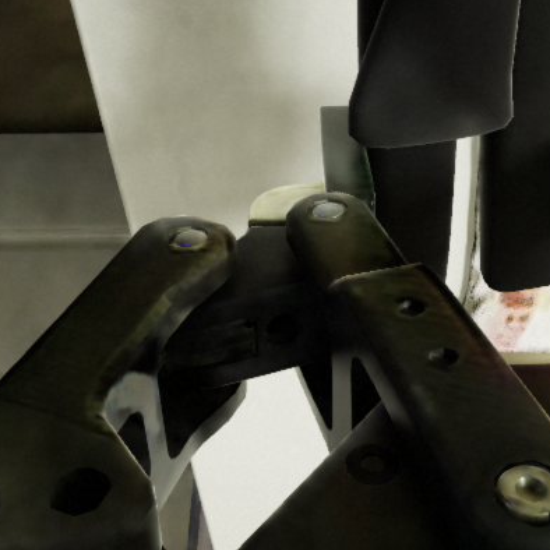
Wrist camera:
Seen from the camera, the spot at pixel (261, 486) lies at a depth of 32.5 centimetres.
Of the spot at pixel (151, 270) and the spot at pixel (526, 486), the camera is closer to the spot at pixel (526, 486).
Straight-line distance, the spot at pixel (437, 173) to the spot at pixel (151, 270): 6.6 centimetres.
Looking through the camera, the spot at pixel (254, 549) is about 7.8 centimetres away.
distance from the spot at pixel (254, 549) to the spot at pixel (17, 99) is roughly 128.3 centimetres
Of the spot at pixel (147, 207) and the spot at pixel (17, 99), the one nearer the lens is the spot at pixel (147, 207).
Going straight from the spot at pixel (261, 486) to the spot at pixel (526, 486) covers 26.1 centimetres.
